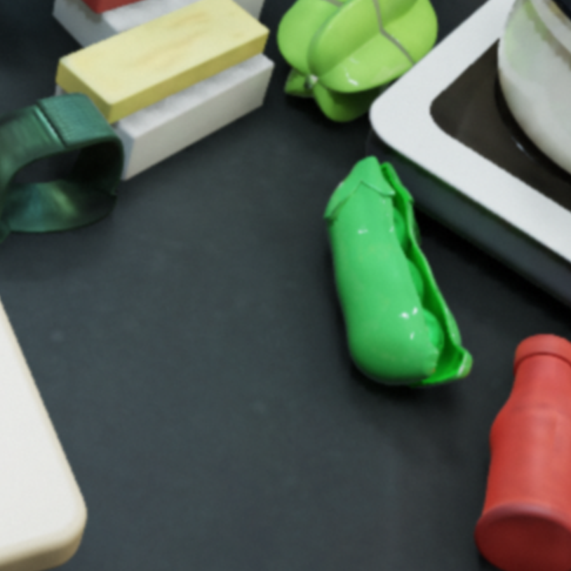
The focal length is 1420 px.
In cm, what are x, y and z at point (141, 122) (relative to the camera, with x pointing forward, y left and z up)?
(46.8, 4.7, 5.4)

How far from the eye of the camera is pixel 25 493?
0.26 metres

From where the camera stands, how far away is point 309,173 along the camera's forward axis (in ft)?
1.65

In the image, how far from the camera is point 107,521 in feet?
1.29

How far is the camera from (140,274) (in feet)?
1.49

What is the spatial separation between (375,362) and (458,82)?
0.12 m

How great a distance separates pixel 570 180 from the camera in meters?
0.48

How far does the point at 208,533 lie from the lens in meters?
0.40

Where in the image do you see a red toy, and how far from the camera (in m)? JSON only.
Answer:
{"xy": [538, 436], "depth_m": 0.411}

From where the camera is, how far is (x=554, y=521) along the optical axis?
0.39 meters

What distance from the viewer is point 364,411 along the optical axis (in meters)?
0.44

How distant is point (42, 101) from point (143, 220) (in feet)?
0.18

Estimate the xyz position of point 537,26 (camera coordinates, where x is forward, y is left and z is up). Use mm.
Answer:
(461, -83, 86)
